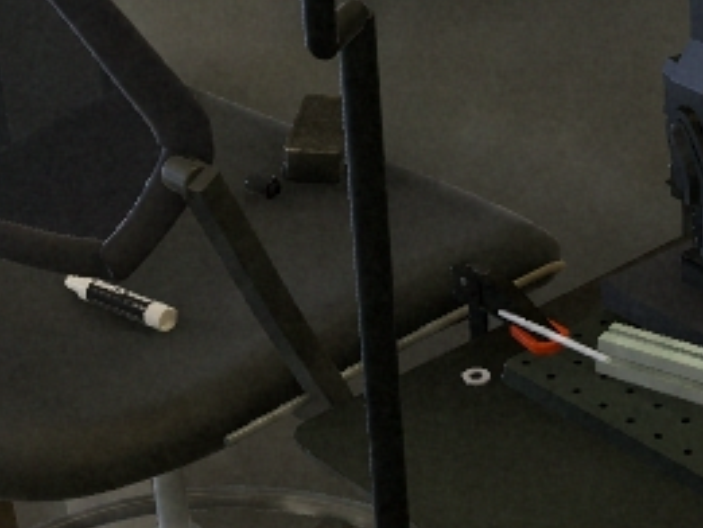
straight-line distance the surface at 189,117 to the surface at 550,321 (feet):
1.1
the surface at 505,259 camera distance (feet):
5.1
the surface at 17,410 / the surface at 416,381 distance (feet):
1.0
